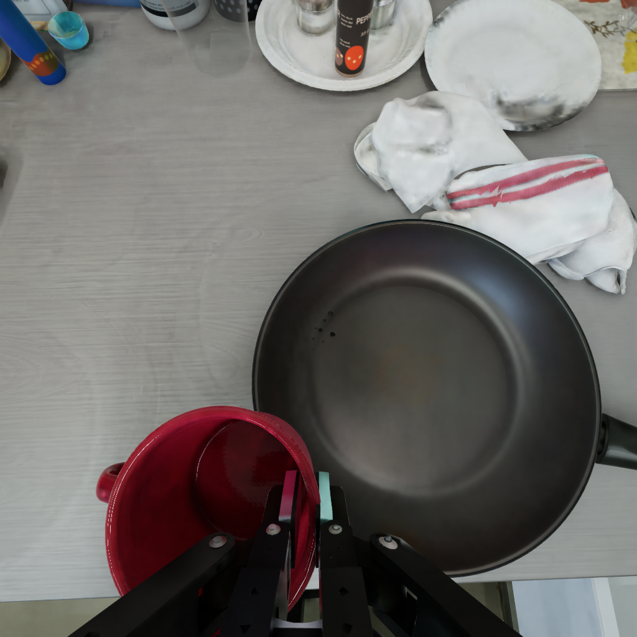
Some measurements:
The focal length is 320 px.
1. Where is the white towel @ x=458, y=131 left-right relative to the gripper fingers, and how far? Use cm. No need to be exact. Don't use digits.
Right by sixteen centimetres
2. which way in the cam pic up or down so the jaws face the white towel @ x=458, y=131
Up
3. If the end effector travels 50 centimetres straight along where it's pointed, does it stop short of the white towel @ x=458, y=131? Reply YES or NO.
NO
